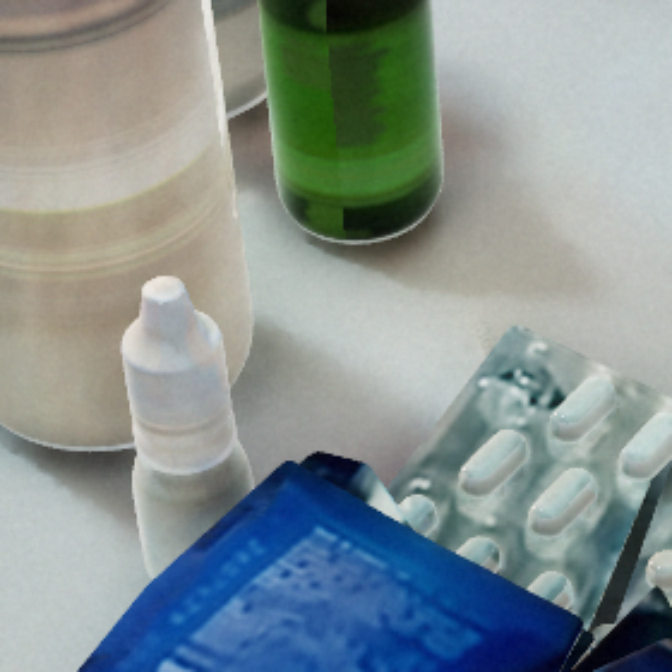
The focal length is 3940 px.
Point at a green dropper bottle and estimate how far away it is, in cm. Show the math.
Position in the image: (358, 54)
Edges: (266, 93), (436, 77)
Apparent size = sqrt((436 - 266)**2 + (93 - 77)**2) = 171 px
Actual size ~ 3.5 cm
Distance from the camera = focal length * actual size / apparent size = 3940 * 3.5 / 171 = 80.6 cm
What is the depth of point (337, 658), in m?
0.687
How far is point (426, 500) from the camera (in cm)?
73.8
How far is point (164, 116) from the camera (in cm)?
74.4
